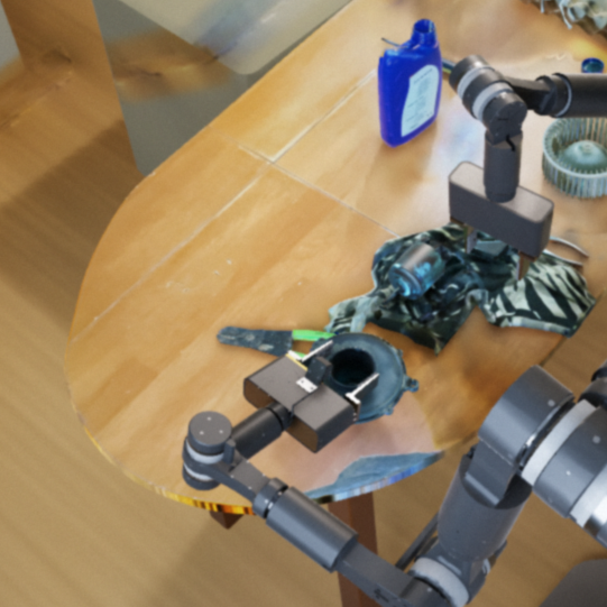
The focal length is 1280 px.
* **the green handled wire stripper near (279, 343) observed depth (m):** 2.00
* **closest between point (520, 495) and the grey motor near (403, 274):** point (520, 495)
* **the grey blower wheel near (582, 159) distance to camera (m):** 2.13
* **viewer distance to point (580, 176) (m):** 2.09
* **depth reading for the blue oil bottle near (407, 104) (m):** 2.17
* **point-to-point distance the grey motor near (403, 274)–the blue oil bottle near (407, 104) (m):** 0.35
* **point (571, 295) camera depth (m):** 2.01
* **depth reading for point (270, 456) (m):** 1.89
